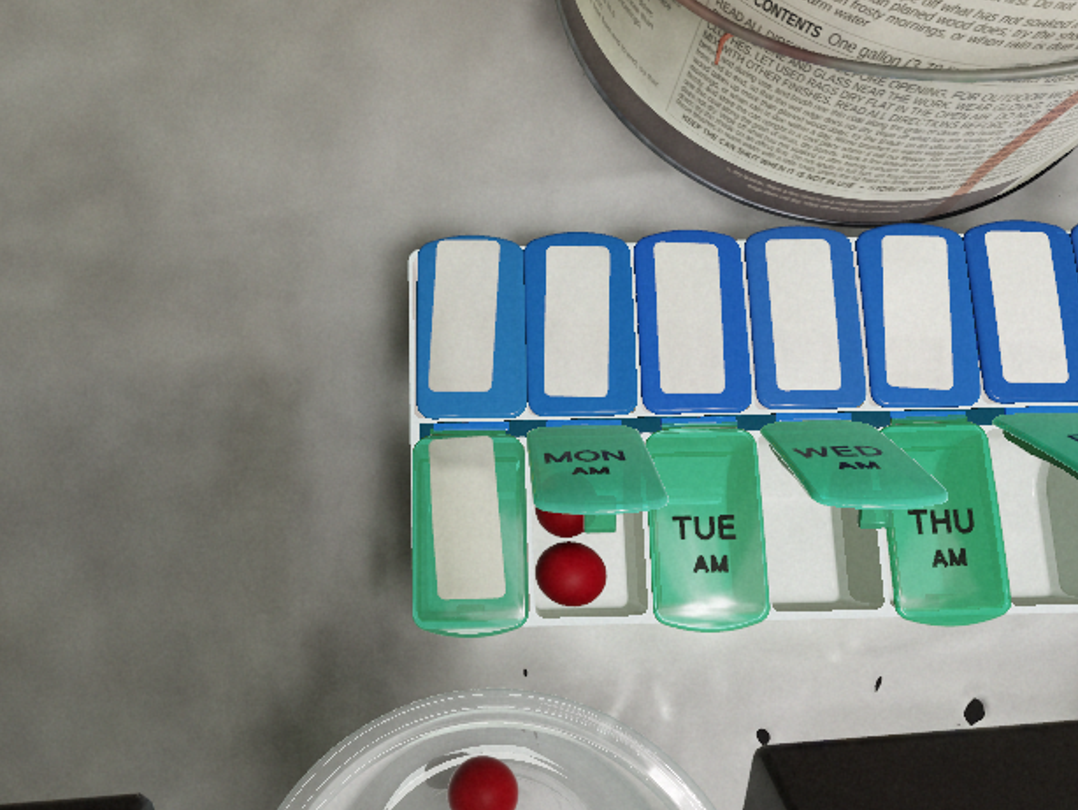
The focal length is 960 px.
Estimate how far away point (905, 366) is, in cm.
22.0
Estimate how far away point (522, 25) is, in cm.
27.3
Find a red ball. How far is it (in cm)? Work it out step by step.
Pixel: (576, 568)
Endpoints: (535, 573), (607, 573)
Span in pixels = 607 - 535 = 72 px
Actual span ≈ 1.7 cm
Distance from the camera = focal length * actual span / span in pixels = 960 * 1.7 / 72 = 22.7 cm
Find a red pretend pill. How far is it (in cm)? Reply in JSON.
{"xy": [483, 786], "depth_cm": 21.2}
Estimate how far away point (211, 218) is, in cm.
26.1
